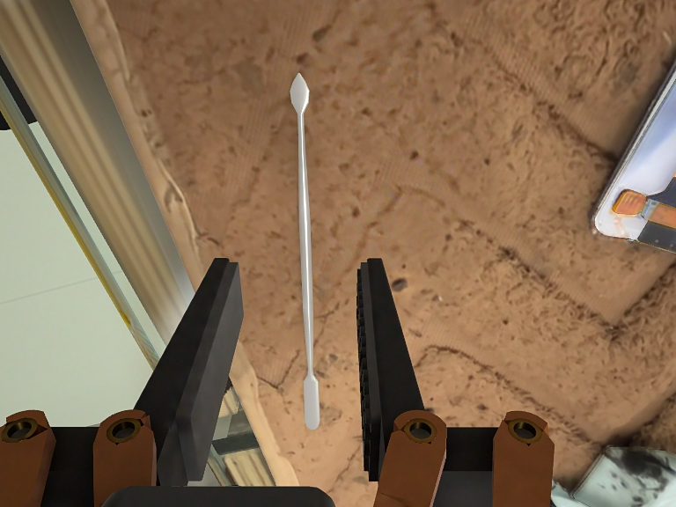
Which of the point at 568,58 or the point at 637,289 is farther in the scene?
the point at 637,289

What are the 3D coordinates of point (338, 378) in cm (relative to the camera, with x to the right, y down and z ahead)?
(0.0, 5.8, 25.9)

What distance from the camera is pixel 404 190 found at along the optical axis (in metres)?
0.213

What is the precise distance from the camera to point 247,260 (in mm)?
228

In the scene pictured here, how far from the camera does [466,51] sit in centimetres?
18.8

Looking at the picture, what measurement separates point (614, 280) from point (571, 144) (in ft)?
0.217

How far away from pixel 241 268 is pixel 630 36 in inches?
6.52

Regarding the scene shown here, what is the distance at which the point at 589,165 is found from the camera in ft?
0.683

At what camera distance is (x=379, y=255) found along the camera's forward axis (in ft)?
0.745

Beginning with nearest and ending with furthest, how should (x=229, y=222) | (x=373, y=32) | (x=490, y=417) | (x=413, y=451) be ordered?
(x=413, y=451) → (x=373, y=32) → (x=229, y=222) → (x=490, y=417)

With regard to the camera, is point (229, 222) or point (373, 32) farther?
point (229, 222)

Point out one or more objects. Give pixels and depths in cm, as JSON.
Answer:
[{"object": "silver metal spudger", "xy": [311, 407], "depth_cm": 26.5}]

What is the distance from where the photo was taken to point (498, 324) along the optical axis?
0.244 m

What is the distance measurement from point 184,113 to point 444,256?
0.115 m

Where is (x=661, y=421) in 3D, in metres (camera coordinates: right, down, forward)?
(0.159, 0.083, 0.273)

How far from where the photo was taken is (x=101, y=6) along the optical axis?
0.182 meters

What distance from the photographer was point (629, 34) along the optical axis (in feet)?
0.609

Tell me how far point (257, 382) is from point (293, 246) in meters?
0.076
